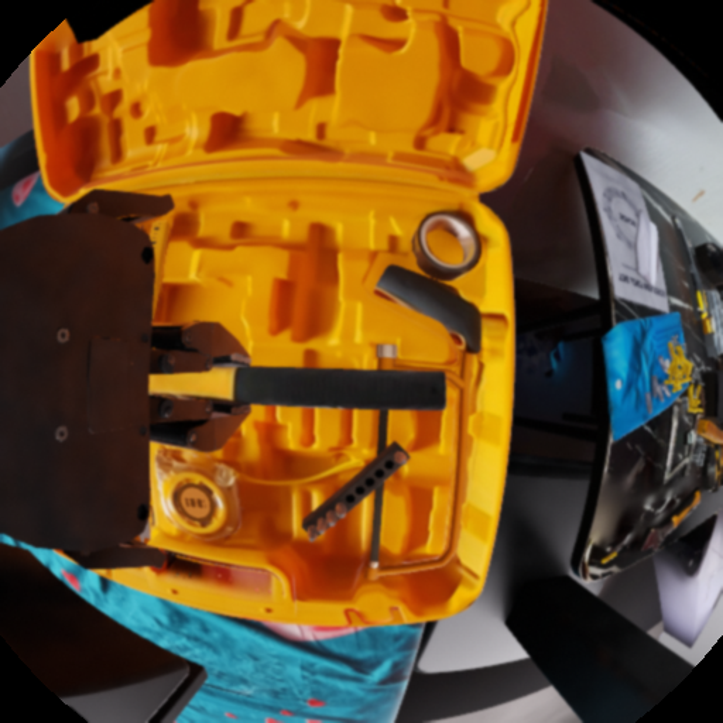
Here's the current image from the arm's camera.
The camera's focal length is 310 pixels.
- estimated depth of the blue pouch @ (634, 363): 0.222 metres.
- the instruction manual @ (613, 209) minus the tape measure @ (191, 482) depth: 0.075 metres.
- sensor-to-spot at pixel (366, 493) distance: 0.176 metres.
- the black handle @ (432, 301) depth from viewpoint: 0.196 metres.
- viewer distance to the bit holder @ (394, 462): 0.178 metres.
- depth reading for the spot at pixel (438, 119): 0.154 metres.
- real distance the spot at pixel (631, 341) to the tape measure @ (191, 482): 0.386 metres.
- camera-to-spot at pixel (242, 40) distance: 0.117 metres.
